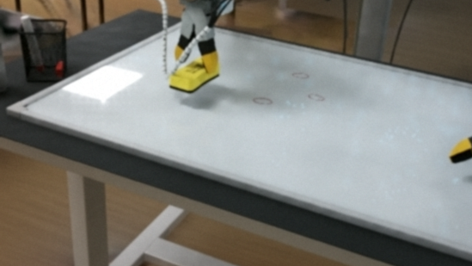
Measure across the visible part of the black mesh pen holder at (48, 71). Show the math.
Real size ≈ 13.1 cm
Edge pixels: (41, 18), (43, 82)
Size in the image = √((43 − 41)² + (82 − 18)²) = 64 px
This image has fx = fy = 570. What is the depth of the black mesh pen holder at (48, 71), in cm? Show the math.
Distance = focal length × real size ÷ size in the image = 570 × 13.1 ÷ 64 = 116.7 cm
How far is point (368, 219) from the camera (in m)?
0.797
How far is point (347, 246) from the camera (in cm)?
76.2
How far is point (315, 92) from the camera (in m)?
1.177
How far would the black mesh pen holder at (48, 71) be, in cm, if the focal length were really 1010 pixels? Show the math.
Distance = focal length × real size ÷ size in the image = 1010 × 13.1 ÷ 64 = 206.7 cm
